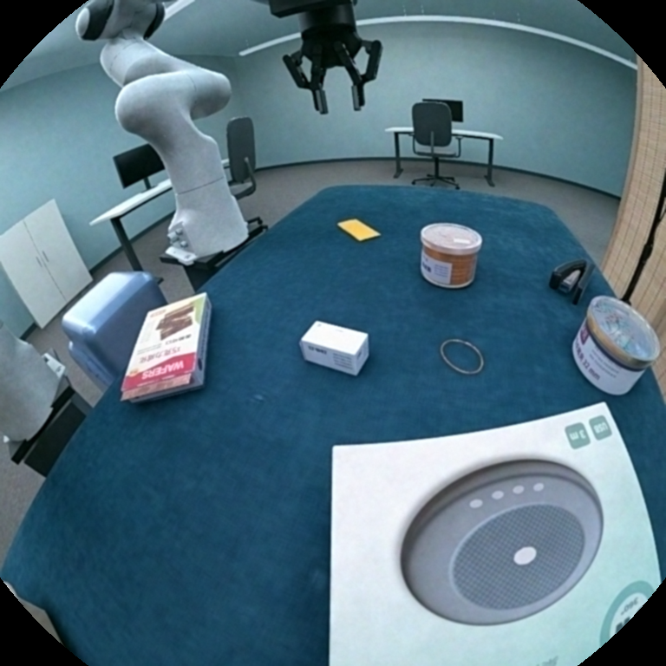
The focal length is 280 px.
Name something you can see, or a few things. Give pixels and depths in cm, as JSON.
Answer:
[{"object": "brown jar", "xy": [464, 265], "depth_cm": 33.1}, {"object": "round white tub", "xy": [616, 368], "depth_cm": 18.2}, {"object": "small white box", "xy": [335, 348], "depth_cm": 26.1}, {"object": "black stapler", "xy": [564, 272], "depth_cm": 31.5}]

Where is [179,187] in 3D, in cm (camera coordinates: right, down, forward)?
(-29.0, -27.3, 43.3)

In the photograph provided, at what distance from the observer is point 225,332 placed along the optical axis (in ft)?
1.15

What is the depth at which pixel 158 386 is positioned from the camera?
26.1cm

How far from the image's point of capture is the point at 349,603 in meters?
0.07

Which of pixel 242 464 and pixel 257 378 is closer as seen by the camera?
pixel 242 464

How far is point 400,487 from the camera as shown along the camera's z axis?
0.11 m

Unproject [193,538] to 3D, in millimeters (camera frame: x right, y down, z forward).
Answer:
(-112, 165, 168)

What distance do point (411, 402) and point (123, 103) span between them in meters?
0.58

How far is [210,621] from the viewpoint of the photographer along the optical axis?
0.12 metres

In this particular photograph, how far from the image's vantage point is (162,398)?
28.0cm

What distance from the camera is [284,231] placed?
581 mm

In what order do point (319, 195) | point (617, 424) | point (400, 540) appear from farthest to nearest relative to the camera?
point (319, 195) > point (617, 424) > point (400, 540)

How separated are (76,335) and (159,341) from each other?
0.29 metres

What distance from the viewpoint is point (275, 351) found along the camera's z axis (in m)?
0.31

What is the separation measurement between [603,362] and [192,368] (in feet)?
1.39

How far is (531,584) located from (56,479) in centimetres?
44.3

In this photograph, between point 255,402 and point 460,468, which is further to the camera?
point 255,402
